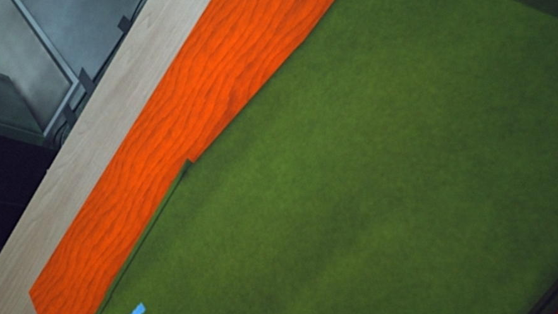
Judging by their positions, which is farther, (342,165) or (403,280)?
(342,165)

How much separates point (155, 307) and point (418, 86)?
15.1 cm

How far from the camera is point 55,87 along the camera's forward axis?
1.852m

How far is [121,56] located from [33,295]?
0.255m

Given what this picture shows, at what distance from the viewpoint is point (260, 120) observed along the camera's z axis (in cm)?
21.6

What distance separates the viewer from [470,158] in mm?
160

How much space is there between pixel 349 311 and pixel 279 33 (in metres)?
0.131

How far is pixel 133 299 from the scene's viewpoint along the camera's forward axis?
0.236 m

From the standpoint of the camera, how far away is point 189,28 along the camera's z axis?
1.400 feet

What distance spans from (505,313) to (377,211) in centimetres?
5.1

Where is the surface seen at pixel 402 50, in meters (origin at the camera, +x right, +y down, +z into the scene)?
(0.046, -0.039, 0.184)

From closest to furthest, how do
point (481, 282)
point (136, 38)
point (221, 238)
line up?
1. point (481, 282)
2. point (221, 238)
3. point (136, 38)

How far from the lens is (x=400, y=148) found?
175mm

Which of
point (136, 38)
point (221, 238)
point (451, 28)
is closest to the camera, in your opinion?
point (451, 28)

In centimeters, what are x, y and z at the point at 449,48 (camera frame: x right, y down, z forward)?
(5.9, -3.8, 17.3)

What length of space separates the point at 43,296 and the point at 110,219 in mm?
73

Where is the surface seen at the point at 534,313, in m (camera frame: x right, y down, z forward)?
(0.073, 0.045, 0.141)

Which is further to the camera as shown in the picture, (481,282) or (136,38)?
(136,38)

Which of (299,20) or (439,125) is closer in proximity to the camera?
(439,125)

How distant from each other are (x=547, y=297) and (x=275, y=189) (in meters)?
0.103

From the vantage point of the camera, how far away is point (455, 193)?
0.525ft

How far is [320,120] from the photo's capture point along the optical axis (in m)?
0.198

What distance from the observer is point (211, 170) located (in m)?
0.226
